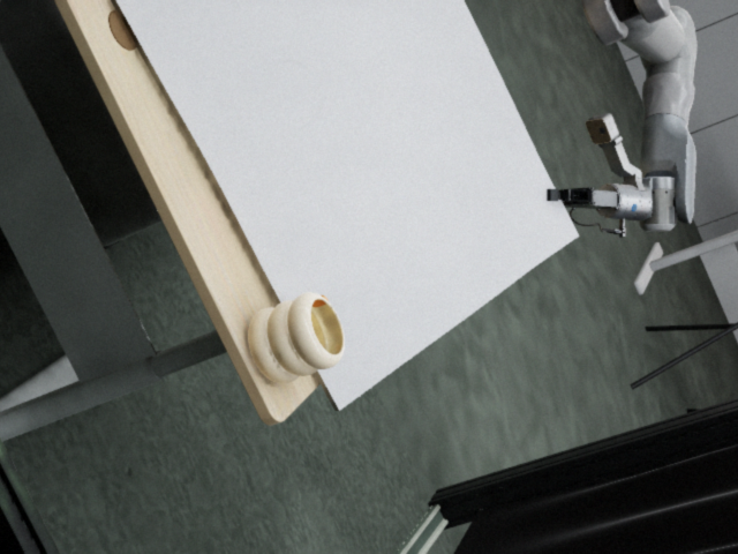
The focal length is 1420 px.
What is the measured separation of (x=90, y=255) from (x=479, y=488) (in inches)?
64.97

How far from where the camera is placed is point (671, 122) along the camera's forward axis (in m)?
2.39

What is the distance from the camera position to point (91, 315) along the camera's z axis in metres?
2.08

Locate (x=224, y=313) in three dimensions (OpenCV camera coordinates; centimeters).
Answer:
(-18.8, 4.7, 184.0)

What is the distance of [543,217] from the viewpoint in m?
2.17

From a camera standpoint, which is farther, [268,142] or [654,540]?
[654,540]

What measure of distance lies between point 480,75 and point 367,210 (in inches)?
11.36

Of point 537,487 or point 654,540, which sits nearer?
point 654,540

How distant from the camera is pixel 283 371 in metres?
1.86

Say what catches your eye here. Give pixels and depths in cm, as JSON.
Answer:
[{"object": "cream ribbed cup", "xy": [303, 323], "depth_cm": 182.0}]

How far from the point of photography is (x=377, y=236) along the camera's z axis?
79.90 inches

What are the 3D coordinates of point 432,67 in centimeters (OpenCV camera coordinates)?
(9.4, -30.9, 208.8)

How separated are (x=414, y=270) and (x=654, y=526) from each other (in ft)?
3.79

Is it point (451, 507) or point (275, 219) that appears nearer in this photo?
point (275, 219)

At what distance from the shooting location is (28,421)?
2.16 m

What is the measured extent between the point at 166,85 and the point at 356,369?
47.6 cm

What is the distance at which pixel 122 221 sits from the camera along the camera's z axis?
8.073ft

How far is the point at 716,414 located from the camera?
320.0 centimetres
